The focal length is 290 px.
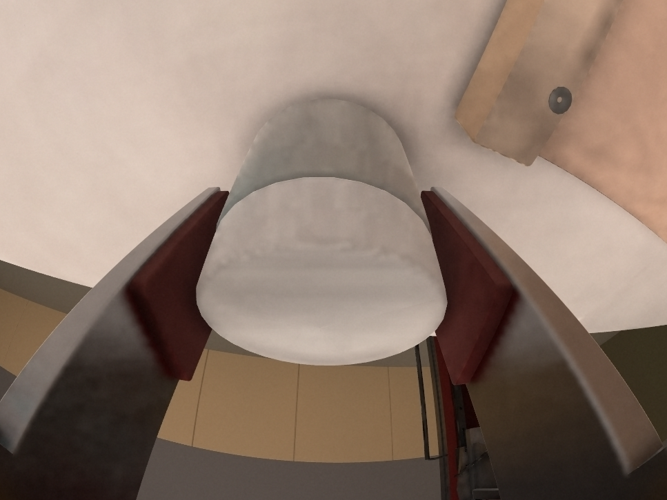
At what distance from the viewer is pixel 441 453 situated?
467 millimetres

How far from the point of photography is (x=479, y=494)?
287mm

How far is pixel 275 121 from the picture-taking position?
6.8cm

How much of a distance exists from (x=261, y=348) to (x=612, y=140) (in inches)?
5.40

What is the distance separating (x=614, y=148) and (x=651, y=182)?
0.046 meters

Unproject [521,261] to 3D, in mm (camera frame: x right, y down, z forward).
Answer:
(30, 2, 39)

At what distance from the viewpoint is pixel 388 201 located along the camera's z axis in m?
0.046

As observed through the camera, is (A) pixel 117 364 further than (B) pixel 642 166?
No

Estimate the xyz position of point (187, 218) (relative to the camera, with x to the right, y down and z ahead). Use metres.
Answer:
(-0.030, -0.006, 0.054)

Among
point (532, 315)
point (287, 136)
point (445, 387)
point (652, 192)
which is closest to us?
point (532, 315)

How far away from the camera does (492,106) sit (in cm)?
5.5

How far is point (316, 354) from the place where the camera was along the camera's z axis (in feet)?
0.215

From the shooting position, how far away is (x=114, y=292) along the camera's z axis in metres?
0.032

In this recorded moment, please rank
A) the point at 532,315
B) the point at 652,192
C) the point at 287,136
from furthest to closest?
1. the point at 652,192
2. the point at 287,136
3. the point at 532,315

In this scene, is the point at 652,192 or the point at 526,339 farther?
the point at 652,192

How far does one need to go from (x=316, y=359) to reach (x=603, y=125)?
12.2 cm

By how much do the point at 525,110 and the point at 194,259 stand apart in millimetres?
81

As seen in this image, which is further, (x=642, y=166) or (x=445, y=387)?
(x=445, y=387)

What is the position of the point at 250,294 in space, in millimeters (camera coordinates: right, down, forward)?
(-14, 7, 46)

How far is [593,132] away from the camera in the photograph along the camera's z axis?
2.64 inches

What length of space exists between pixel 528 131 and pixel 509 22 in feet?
0.093

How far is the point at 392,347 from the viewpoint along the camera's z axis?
6.2 centimetres

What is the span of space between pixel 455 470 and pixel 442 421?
5.24 inches
